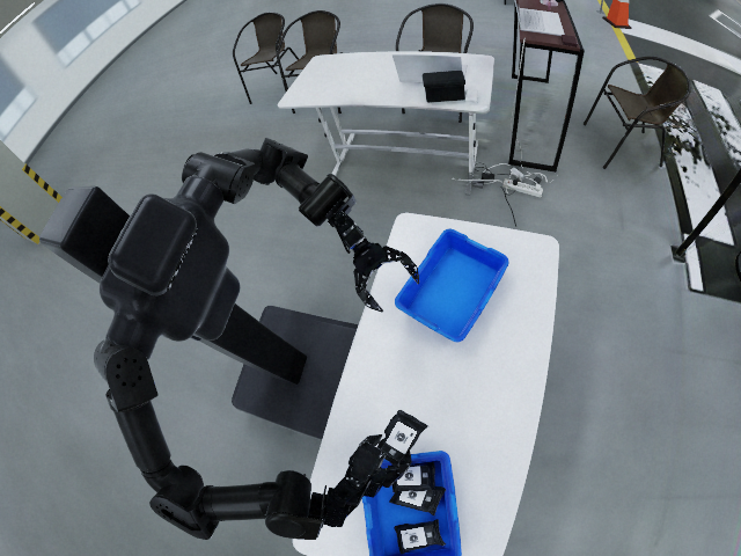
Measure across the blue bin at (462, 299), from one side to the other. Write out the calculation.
Real size ≈ 24.1 cm
Edges: (420, 263), (487, 303)
Size in pixels = sqrt((487 - 420)^2 + (303 - 263)^2) = 78 px
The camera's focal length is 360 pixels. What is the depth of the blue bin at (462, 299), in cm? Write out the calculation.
Depth = focal length * real size / size in pixels = 360 * 24.1 / 78 = 111.2 cm
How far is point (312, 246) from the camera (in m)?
2.266
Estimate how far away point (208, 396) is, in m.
1.940
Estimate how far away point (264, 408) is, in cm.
157.6
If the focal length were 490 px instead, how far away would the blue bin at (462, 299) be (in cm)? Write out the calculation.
Depth = focal length * real size / size in pixels = 490 * 24.1 / 78 = 151.4 cm
